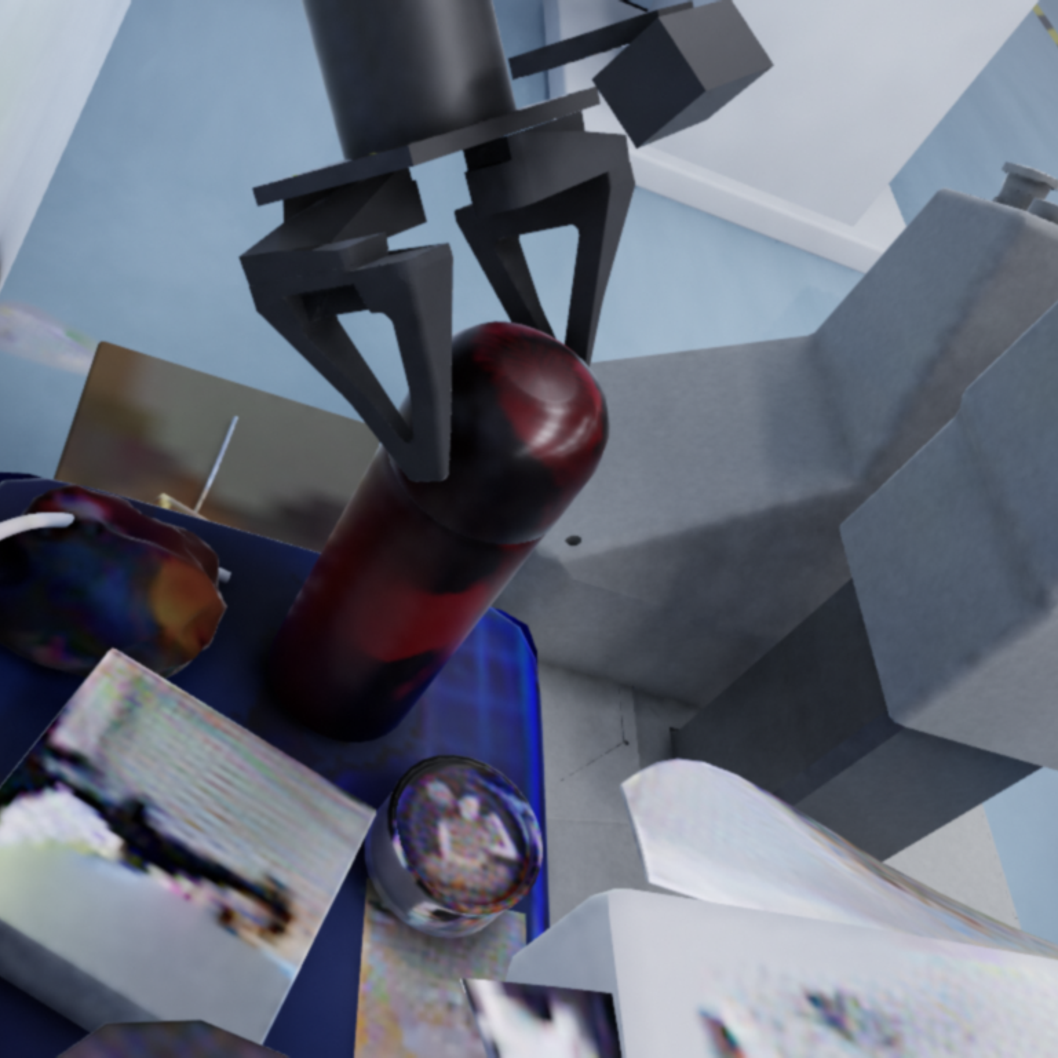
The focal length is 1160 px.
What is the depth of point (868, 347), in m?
0.854
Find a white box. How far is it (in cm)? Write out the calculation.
Pixel: (227, 863)
Opposite edges: (5, 780), (302, 963)
Apparent size = √((302 - 5)² + (963 - 780)²) = 349 px
Physical size ≈ 12.0 cm
Distance from the camera = focal length · physical size / apparent size = 1160 · 12.0 / 349 = 39.9 cm
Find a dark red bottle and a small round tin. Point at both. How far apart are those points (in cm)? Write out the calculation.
Dark red bottle: pixel (524, 409), depth ≈ 37.6 cm
Small round tin: pixel (453, 843), depth ≈ 47.1 cm
Gap in the image plane ≈ 16.7 cm
Depth gap = 47.1 - 37.6 = 9.5 cm
Total distance = √(gap in the image plane² + depth gap²) = √(16.7² + 9.5²) = 19.2 cm
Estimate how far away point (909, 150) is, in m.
1.988
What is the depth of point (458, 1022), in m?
0.454
